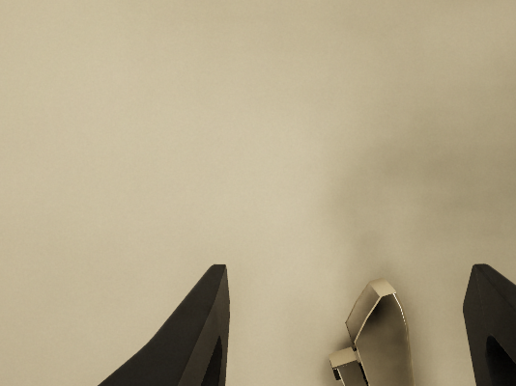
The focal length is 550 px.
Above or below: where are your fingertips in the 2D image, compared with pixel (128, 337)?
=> Above
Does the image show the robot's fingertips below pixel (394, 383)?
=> No
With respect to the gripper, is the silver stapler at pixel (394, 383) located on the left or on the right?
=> Right
